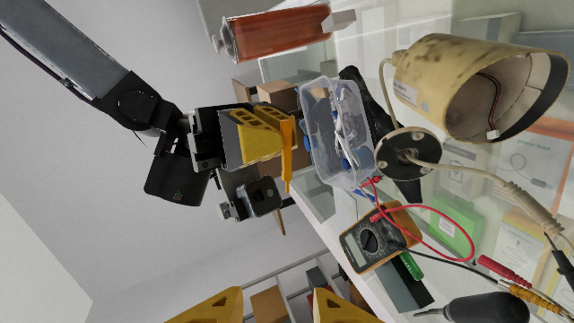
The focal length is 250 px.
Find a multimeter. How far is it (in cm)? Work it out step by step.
Position in the image: (372, 233)
Edge pixels: (360, 219), (389, 259)
Size in pixels = √((389 - 360)² + (259 - 219)²) = 49 px
Real size ≈ 7.1 cm
Distance from the camera = focal length · real size / size in pixels = 250 · 7.1 / 49 = 36.2 cm
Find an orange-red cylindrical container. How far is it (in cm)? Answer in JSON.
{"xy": [265, 36], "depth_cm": 35.6}
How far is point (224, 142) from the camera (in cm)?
23.9
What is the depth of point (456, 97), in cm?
22.5
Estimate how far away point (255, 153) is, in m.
0.218
